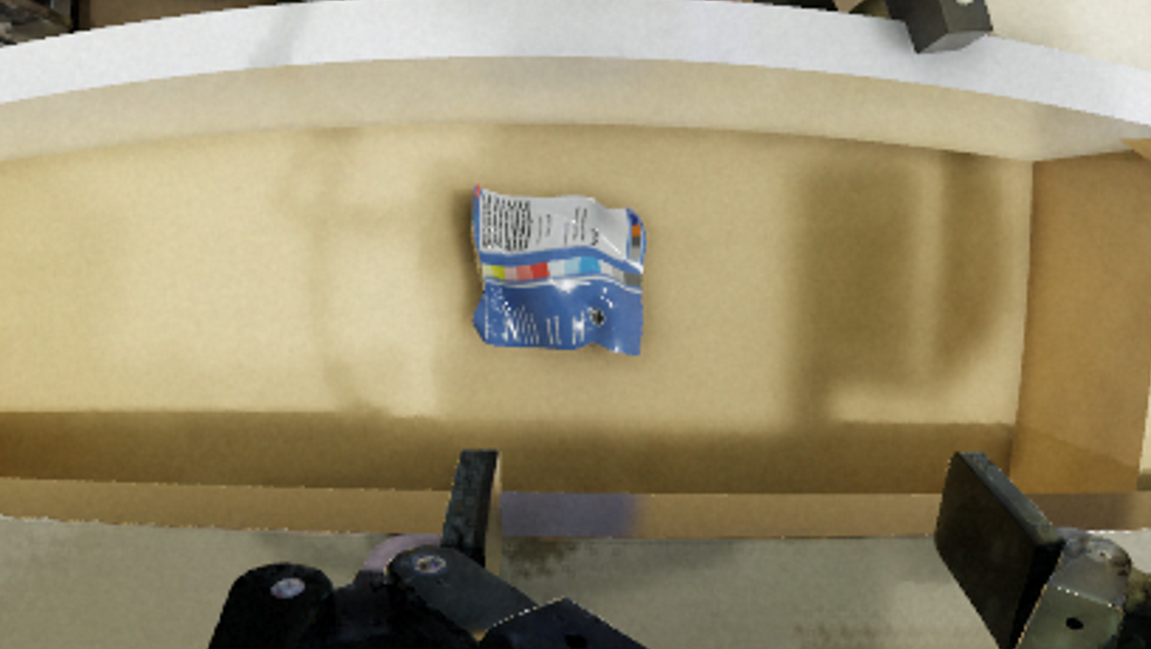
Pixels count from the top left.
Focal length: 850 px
### Let me know the depth of the blue sachet. (in mm)
350mm.

### Tell me the width of the blue sachet in the real world. (in mm)
70mm.

